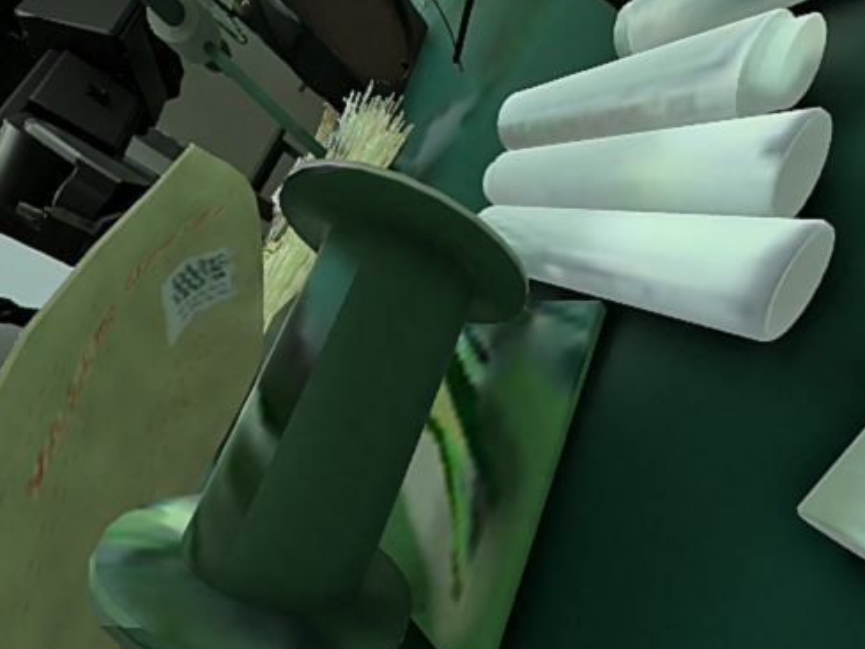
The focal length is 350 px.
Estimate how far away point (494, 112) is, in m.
0.165
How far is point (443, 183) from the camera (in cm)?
17.5
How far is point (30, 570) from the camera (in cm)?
9.7
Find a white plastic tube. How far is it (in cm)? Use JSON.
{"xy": [757, 262], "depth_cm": 4.9}
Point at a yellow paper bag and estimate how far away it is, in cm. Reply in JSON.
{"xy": [122, 338], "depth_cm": 13.9}
